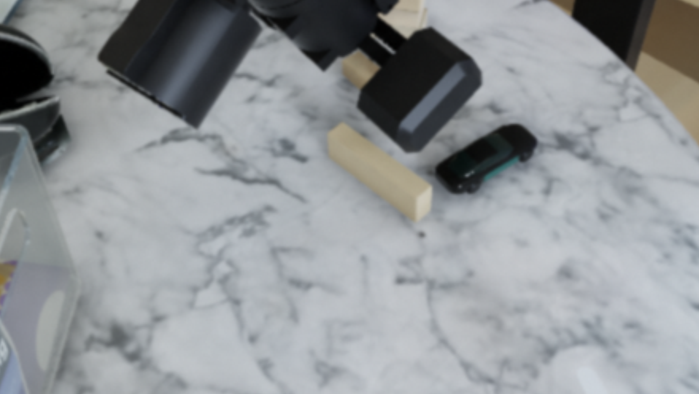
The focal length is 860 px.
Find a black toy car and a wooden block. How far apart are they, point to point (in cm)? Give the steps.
Black toy car: pixel (466, 175), depth: about 52.6 cm
Wooden block: pixel (361, 167), depth: about 53.3 cm
Gap in the image plane: about 6.4 cm
Depth gap = 53.3 - 52.6 = 0.7 cm
Straight-line distance = sqrt(gap in the image plane^2 + depth gap^2) = sqrt(6.4^2 + 0.7^2) = 6.4 cm
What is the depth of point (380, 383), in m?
0.45
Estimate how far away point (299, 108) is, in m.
0.59
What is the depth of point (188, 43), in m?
0.40
